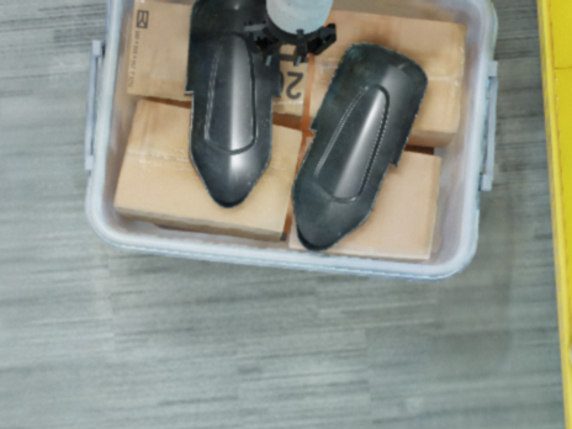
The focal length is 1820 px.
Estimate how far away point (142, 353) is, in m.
3.265
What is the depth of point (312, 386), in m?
3.267
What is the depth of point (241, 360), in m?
3.267
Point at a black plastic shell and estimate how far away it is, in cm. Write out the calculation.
Location: (382, 78)
Edge pixels: (311, 251), (391, 49)
Size in the image = √((391 - 311)² + (251 - 49)²) = 217 px
True size ≈ 32.7 cm
Depth = focal length · true size / size in the image = 1820 · 32.7 / 217 = 274.3 cm
